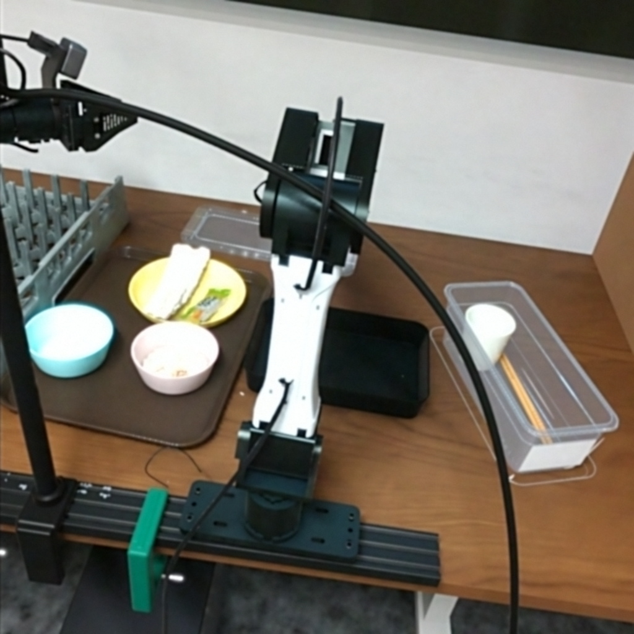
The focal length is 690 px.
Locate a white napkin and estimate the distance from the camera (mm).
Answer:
[161, 304], 1065 mm

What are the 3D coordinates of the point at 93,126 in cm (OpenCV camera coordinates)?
(-29.1, -24.8, 90.3)

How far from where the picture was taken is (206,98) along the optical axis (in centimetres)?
129.0

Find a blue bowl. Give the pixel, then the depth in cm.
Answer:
[85,337], 103.5 cm

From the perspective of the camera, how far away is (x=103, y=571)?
1182mm

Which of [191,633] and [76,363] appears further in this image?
[191,633]

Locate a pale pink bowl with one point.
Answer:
(166, 332)

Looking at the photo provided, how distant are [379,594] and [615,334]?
0.81 m

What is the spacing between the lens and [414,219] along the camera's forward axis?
1.41 metres

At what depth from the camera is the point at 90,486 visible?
820 mm

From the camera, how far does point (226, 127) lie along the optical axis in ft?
4.34

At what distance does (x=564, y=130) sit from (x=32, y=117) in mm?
907

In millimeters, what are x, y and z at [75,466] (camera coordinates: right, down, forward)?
(-301, 186, 863)

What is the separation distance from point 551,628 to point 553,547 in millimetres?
883

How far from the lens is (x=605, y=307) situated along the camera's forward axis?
1.28 m

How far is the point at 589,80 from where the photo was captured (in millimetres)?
1210

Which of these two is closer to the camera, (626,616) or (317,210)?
(317,210)

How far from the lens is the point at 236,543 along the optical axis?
0.77m

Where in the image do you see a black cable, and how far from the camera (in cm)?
[505, 476], 60.2 cm

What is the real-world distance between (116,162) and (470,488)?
0.94 meters

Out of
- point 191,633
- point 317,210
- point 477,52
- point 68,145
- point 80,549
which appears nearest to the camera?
point 317,210
